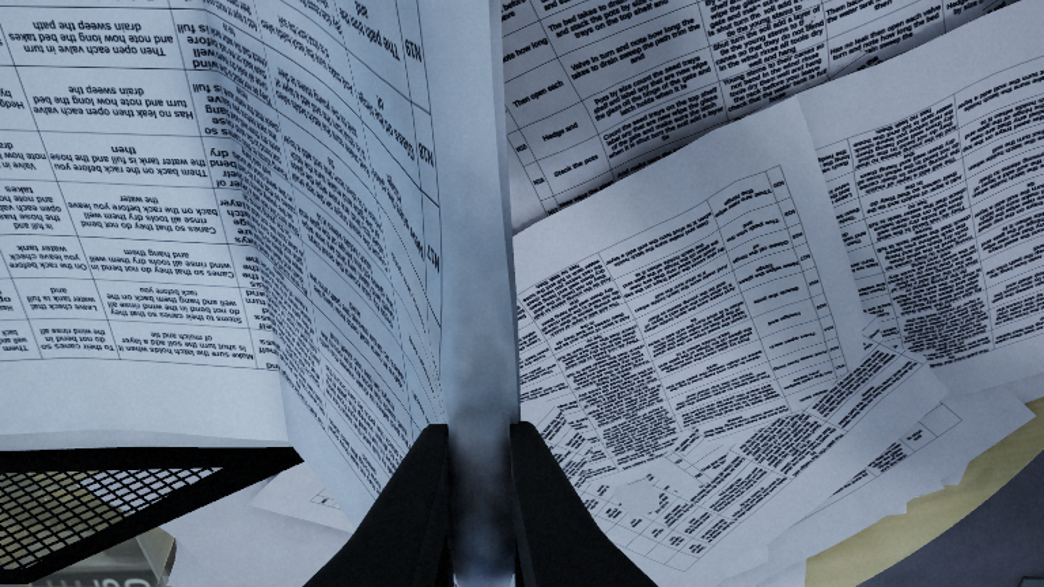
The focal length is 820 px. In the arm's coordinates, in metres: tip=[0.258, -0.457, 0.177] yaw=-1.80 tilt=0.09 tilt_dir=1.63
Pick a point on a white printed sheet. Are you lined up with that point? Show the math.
White printed sheet: at (673, 284)
Spot straight below the gripper: (531, 9)
Error right in the image ≈ 0.065 m
Error up in the image ≈ -0.123 m
Image right, in the arm's axes = (cos(yaw), sin(yaw)) = (cos(-1.80), sin(-1.80)) = (-0.227, -0.974)
Image up, in the arm's axes = (-sin(yaw), cos(yaw)) = (0.974, -0.227)
Move = error right * image right + error up * image up = 0.065 * (-0.227, -0.974) + (-0.123) * (0.974, -0.227) = (-0.135, -0.035) m
Goal = tip + move = (0.258, -0.457) + (-0.135, -0.035) = (0.123, -0.492) m
Distance to move = sqrt((-0.135)^2 + (-0.035)^2) = 0.139 m
Lined up (within 0.02 m)? 0.139 >= 0.02, so no
